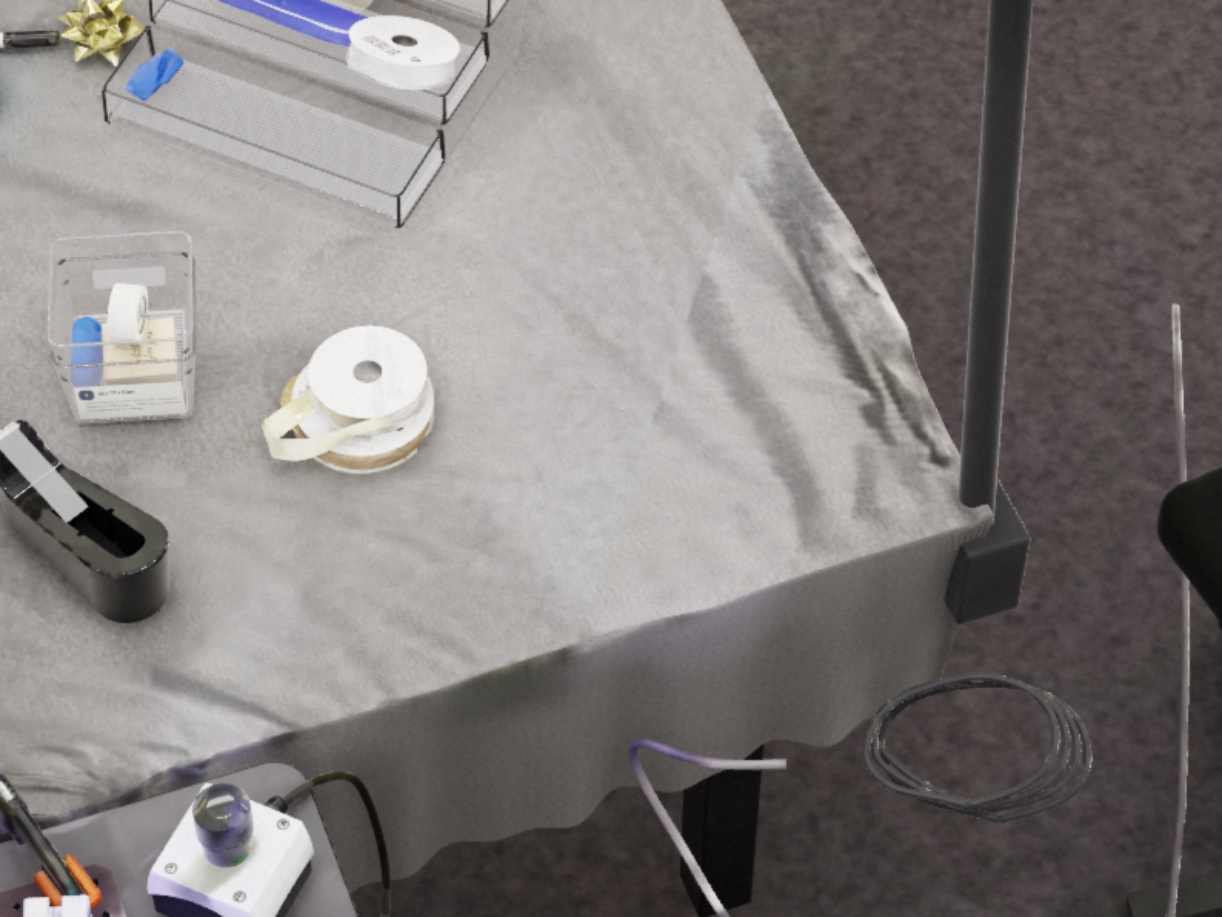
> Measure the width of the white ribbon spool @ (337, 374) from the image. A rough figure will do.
0.1 metres
